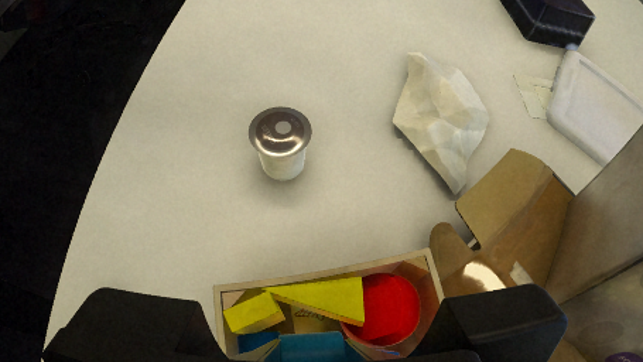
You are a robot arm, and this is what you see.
move to the crumpled paper at [452, 111] in tool frame ... 14.2 centimeters to the right, 6.8 centimeters up, 20.8 centimeters forward
